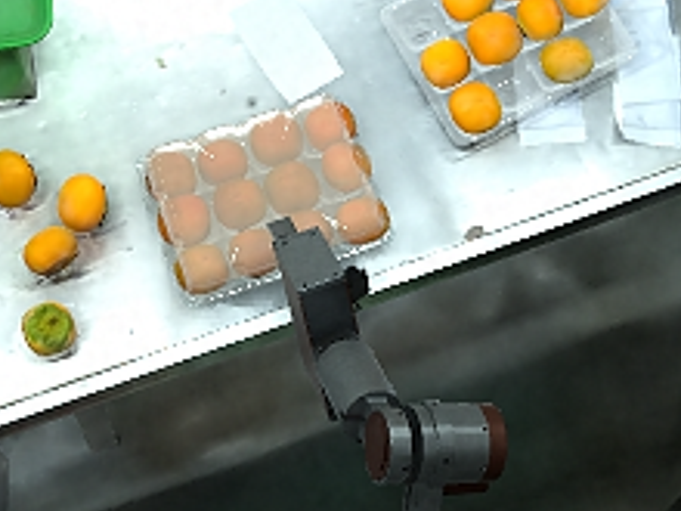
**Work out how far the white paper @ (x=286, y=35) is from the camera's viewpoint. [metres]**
1.98 metres.

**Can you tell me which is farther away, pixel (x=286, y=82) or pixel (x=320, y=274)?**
Pixel (x=286, y=82).

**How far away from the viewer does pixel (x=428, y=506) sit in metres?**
1.63 metres.

